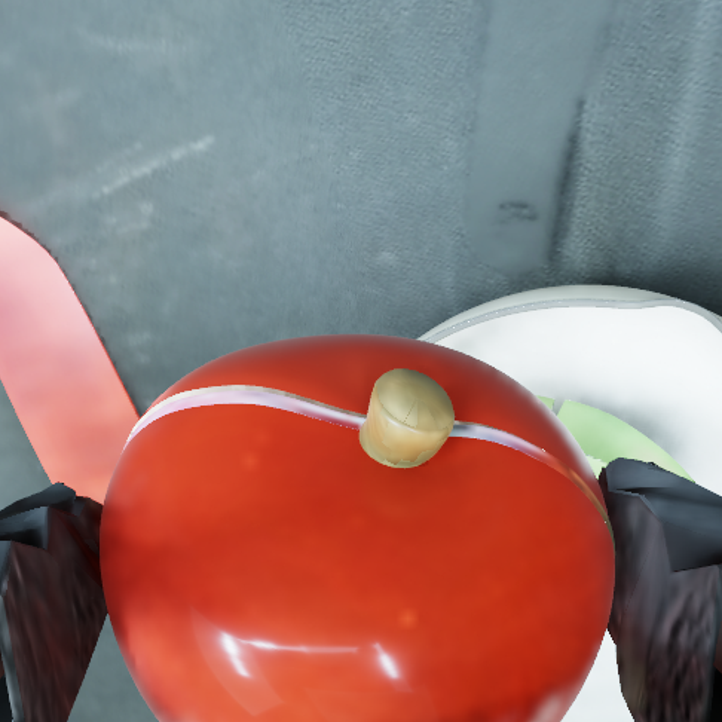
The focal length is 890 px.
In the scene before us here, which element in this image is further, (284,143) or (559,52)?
(284,143)

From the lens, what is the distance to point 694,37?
193 mm

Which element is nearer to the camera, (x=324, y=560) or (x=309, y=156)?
(x=324, y=560)

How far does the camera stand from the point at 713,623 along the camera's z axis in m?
0.074

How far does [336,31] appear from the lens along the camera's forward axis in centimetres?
21.2

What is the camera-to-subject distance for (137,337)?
10.22 inches

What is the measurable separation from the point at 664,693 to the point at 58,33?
216mm

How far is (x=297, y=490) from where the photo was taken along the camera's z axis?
79 millimetres

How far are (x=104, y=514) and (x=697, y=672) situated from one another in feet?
0.187

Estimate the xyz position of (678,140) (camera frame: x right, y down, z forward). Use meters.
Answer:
(0.069, -0.048, 0.201)

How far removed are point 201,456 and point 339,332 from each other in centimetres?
15.9

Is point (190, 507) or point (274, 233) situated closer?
point (190, 507)

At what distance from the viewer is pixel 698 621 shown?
7.5 centimetres

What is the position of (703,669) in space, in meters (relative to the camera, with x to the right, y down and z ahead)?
(0.029, 0.026, 0.076)

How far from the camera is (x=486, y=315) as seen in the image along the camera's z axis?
18.9 cm

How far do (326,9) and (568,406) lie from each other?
0.360 ft

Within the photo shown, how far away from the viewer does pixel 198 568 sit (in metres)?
0.076
